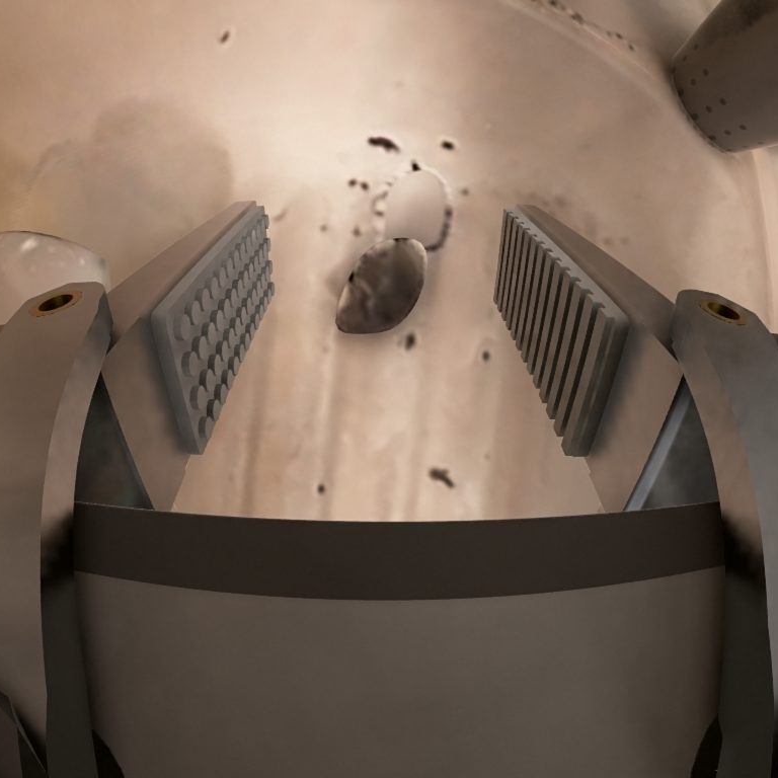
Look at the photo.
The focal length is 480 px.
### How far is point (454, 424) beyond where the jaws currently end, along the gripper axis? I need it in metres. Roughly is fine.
0.02 m

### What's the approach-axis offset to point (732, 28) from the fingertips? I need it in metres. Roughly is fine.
0.03 m

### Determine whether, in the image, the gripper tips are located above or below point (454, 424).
above

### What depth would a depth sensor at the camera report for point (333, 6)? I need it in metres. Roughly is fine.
0.11 m

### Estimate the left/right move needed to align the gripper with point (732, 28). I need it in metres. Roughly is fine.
right by 0.10 m

